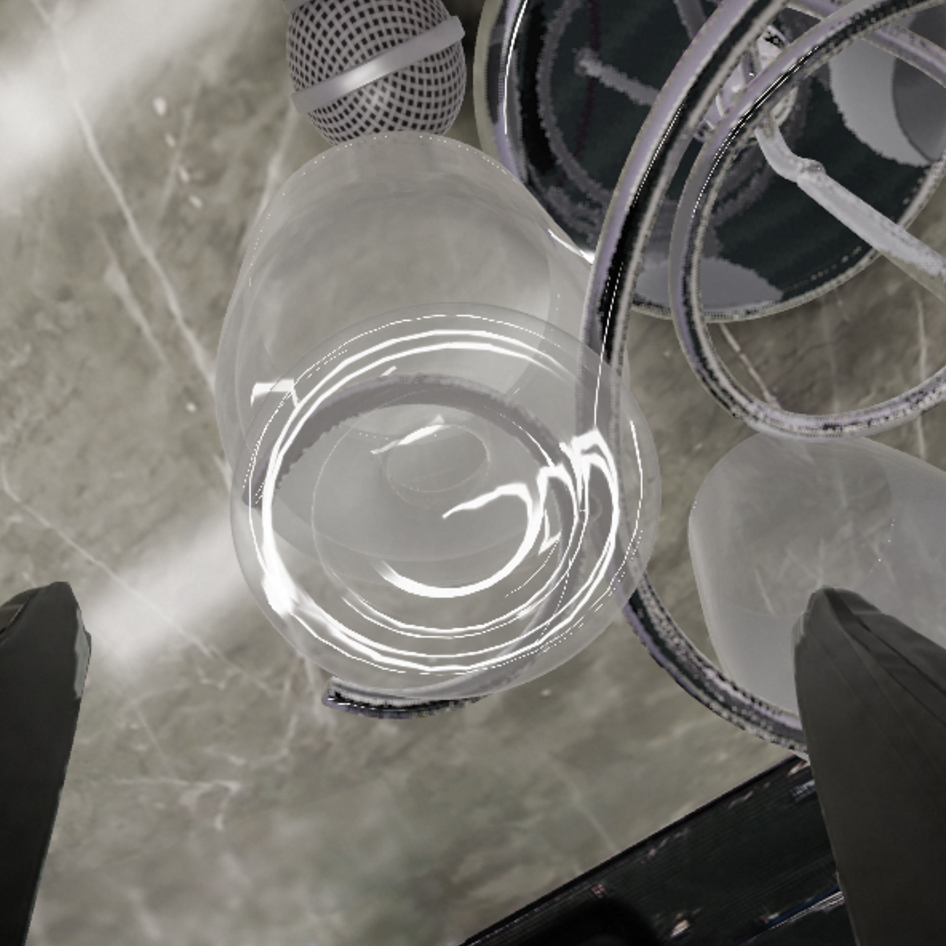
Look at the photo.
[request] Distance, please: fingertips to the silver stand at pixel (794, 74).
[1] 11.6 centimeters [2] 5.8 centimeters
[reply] 1
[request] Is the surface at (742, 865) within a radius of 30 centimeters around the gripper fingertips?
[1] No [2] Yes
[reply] 1
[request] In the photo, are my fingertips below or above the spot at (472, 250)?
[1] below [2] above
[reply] 1
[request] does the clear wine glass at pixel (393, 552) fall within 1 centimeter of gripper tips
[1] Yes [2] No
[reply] 2
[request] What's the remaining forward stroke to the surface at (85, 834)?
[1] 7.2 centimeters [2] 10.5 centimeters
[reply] 2
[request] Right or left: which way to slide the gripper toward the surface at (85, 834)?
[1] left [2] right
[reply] 1
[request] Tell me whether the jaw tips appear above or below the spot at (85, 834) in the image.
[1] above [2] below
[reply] 1
